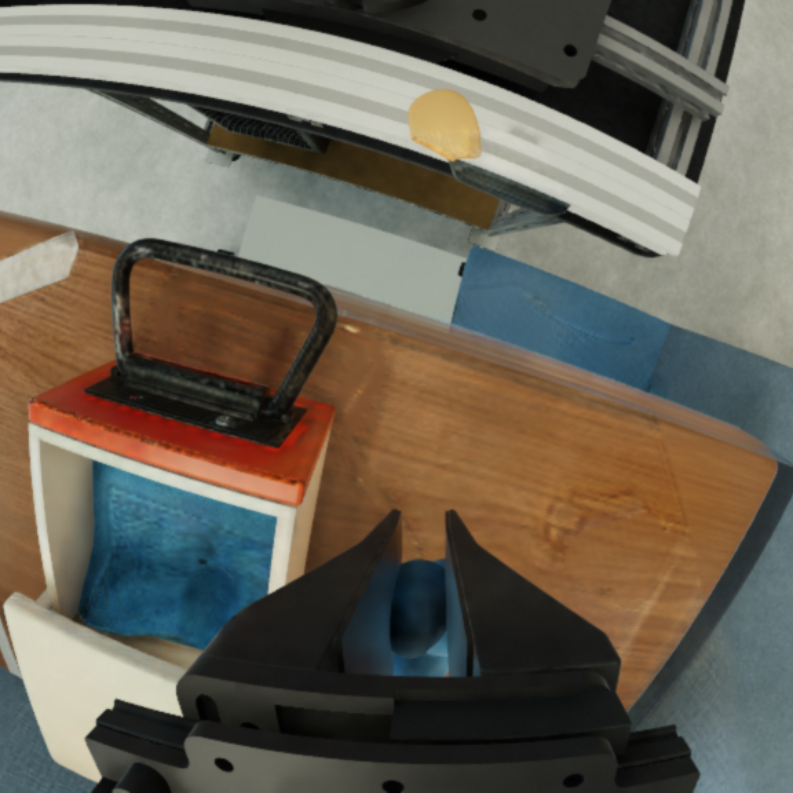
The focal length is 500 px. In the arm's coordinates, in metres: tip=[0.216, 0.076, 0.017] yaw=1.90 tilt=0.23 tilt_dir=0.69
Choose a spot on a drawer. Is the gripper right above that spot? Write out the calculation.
Drawer: pixel (245, 419)
Spot straight below the gripper: (416, 416)
Offset right in the picture ≈ -0.067 m
Offset up in the picture ≈ 0.017 m
Picture right, in the arm's axes = (cos(yaw), sin(yaw)) = (cos(1.90), sin(1.90)) = (-0.323, 0.946)
Picture up, in the arm's axes = (-sin(yaw), cos(yaw)) = (-0.946, -0.323)
Move = offset right · picture right + offset up · picture up = -0.067 · (-0.323, 0.946) + 0.017 · (-0.946, -0.323) = (0.006, -0.069) m
Goal = tip + move = (0.216, 0.076) + (0.006, -0.069) = (0.222, 0.007) m
Distance to move = √(0.006² + (-0.069)²) = 0.069 m
Lined up (within 0.02 m)? 0.069 ≥ 0.02, so no
